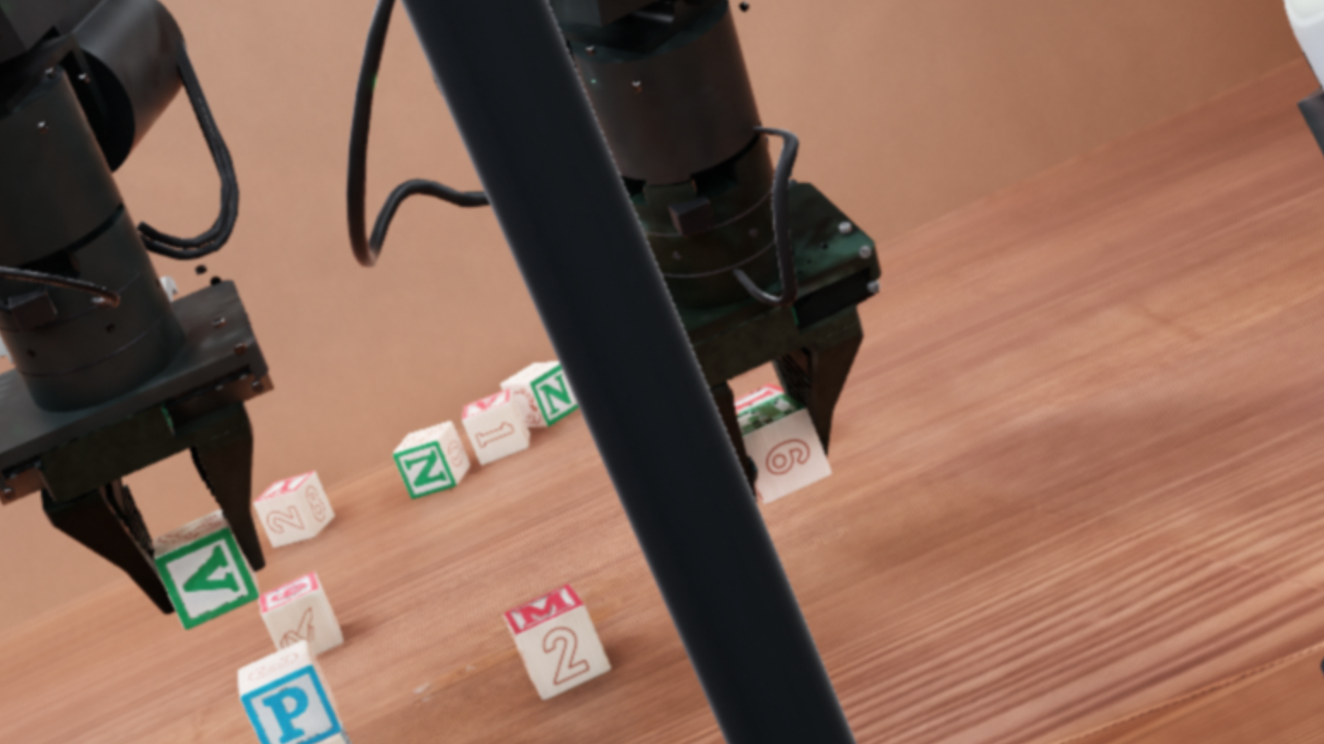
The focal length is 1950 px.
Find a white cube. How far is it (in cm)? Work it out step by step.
Pixel: (797, 445)
Endpoints: (751, 458), (815, 432)
Apparent span = sqrt((815 - 751)^2 + (458 - 432)^2) = 69 px
Real span: about 2.8 cm
Distance = focal length * real span / apparent span = 1950 * 2.8 / 69 = 79.1 cm
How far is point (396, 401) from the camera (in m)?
1.204
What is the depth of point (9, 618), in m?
1.183
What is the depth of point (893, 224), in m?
1.240
